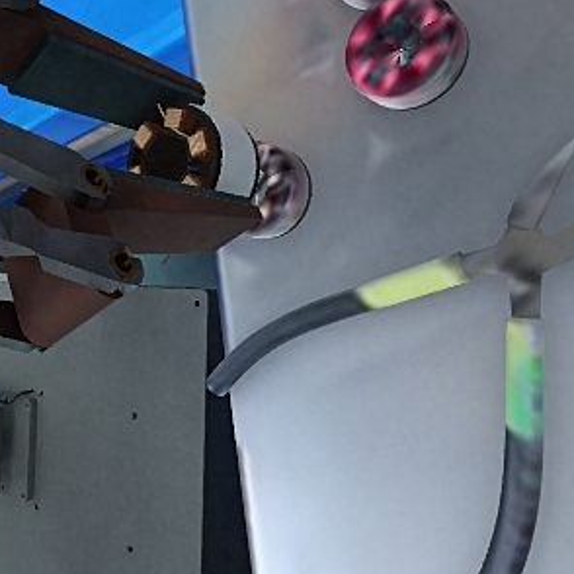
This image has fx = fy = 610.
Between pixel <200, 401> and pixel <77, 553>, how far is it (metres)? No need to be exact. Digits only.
0.35

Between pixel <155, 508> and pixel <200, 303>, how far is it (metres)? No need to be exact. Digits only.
0.29

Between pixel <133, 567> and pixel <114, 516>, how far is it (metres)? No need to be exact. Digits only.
0.07

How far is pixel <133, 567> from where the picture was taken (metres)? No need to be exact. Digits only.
0.85

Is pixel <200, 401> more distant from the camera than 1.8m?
no

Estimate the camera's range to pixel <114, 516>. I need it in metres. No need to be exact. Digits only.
0.87

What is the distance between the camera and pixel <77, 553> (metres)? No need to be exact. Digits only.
0.91

